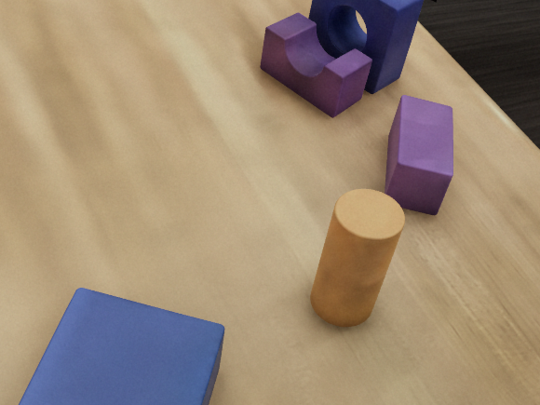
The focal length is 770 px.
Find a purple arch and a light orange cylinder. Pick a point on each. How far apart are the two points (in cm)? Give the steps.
Purple arch: at (307, 67), depth ≈ 58.5 cm
Light orange cylinder: at (354, 295), depth ≈ 42.8 cm
Difference in the image plane ≈ 16.3 cm
Depth difference = 58.5 − 42.8 = 15.7 cm
Straight-line distance = √(difference in the image plane² + depth difference²) = √(16.3² + 15.7²) = 22.6 cm
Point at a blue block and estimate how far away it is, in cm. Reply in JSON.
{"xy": [87, 388], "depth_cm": 34.8}
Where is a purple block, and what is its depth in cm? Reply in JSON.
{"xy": [423, 124], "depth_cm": 53.4}
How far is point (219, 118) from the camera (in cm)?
55.5
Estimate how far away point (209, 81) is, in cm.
58.2
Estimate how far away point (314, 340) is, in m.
0.439
